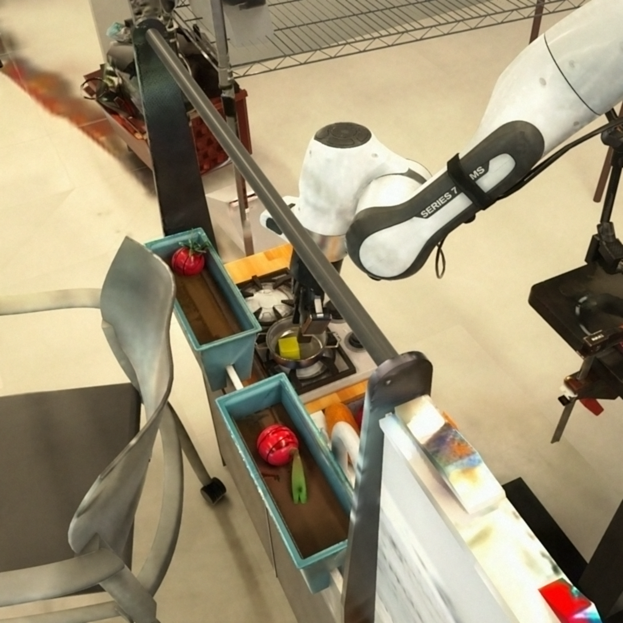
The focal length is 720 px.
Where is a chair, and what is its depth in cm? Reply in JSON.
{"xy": [65, 551], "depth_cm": 112.0}
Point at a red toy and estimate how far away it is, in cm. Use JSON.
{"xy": [185, 263], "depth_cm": 116.1}
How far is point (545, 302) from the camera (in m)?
1.112
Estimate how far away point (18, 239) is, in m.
2.370
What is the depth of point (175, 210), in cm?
118.9
